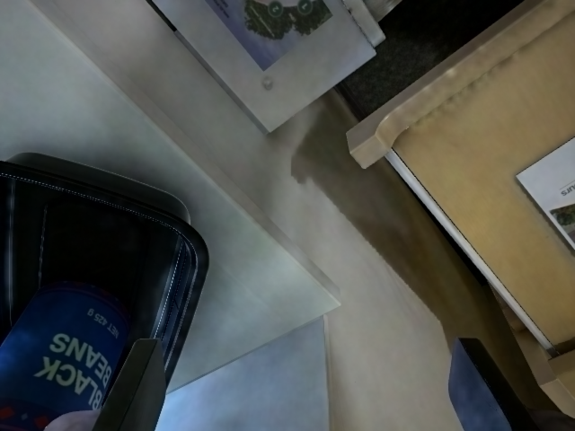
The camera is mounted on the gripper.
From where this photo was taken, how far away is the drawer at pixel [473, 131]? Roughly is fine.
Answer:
About 34 centimetres.
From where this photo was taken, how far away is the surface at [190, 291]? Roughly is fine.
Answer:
About 27 centimetres.
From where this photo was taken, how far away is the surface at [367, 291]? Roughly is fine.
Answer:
About 45 centimetres.
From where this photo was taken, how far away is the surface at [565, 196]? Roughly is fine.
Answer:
About 36 centimetres.
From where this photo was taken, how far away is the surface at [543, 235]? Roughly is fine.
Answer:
About 39 centimetres.
